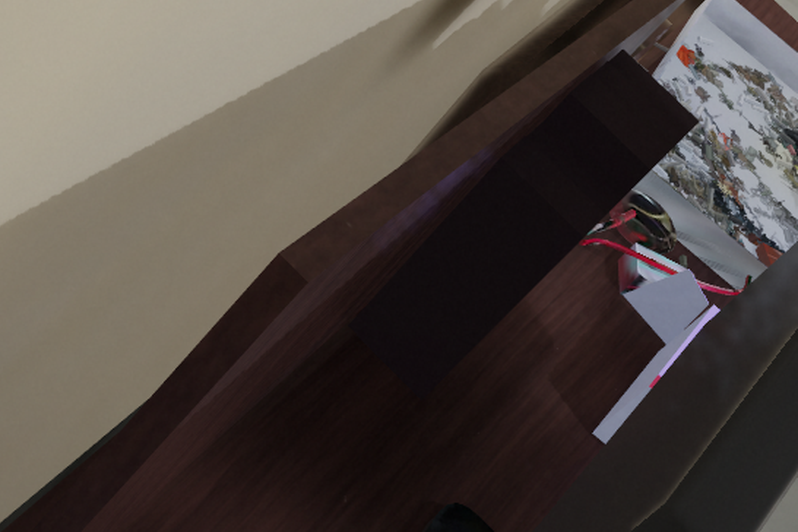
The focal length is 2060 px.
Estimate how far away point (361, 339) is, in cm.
149.0
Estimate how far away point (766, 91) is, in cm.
191.8
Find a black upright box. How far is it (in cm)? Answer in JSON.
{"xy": [453, 287], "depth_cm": 142.1}
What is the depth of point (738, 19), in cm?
193.2
